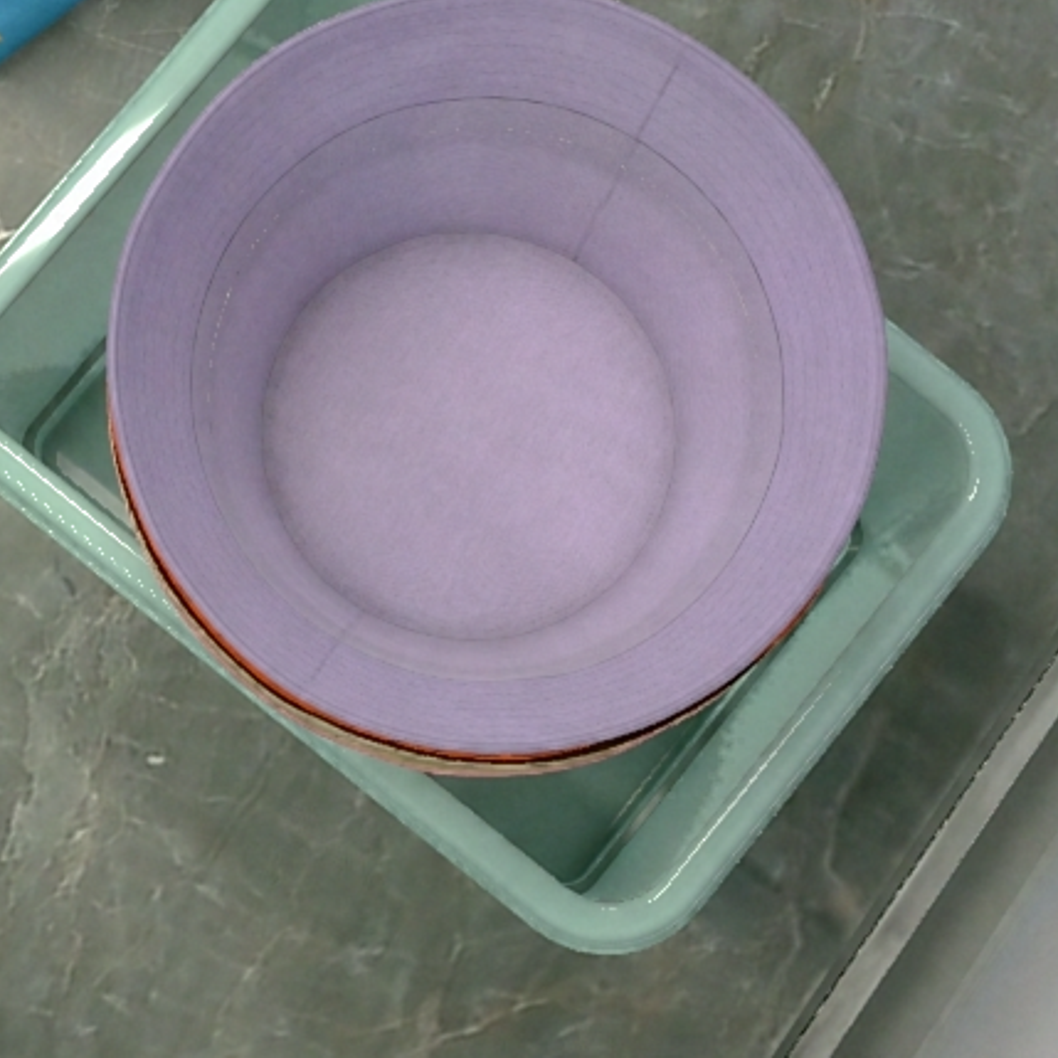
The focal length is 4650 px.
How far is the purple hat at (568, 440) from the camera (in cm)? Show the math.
Actual size ≈ 23.1 cm
Edges: (219, 91), (771, 643)
Size in the image = √((771 - 219)² + (643 - 91)²) = 781 px
Distance = focal length · actual size / size in the image = 4650 · 23.1 / 781 = 137.5 cm
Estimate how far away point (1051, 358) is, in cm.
163.4
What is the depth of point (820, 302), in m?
1.40
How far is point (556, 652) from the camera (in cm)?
143.3
